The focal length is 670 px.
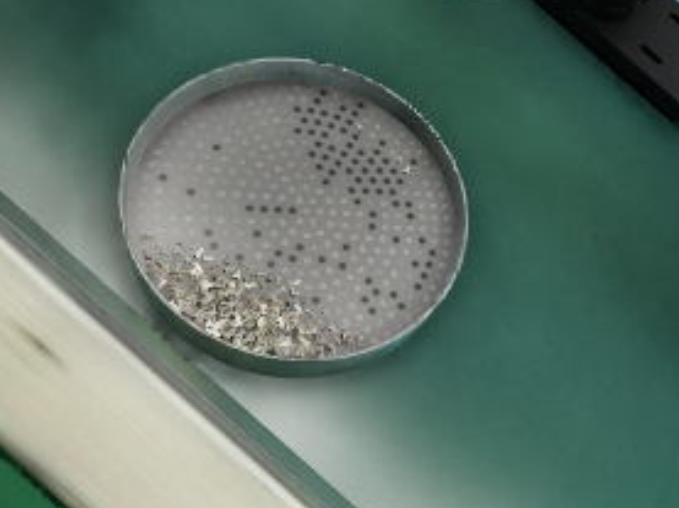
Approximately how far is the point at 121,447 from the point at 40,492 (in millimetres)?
27

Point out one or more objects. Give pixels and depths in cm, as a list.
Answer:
- round metal screw tray (359, 231): 27.6 cm
- pale rail (87, 393): 24.5 cm

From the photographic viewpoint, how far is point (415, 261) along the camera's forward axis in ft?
0.902

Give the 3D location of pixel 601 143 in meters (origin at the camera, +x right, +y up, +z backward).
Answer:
(0.139, 0.058, -0.334)

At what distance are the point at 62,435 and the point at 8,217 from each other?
0.083 metres

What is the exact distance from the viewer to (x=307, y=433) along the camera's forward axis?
25.4 cm

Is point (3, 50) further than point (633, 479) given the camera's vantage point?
Yes

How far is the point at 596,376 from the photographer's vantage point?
28.1cm

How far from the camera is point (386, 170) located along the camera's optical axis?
290 millimetres

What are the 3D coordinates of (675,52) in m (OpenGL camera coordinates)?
(0.190, 0.114, -0.349)

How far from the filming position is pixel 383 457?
0.255m

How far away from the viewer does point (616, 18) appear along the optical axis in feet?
1.133

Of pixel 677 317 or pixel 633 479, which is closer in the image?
pixel 633 479

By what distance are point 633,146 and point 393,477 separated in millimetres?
214

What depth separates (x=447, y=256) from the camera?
0.278 m

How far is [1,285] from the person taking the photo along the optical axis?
0.255 meters

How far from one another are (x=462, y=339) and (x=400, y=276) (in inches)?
1.51
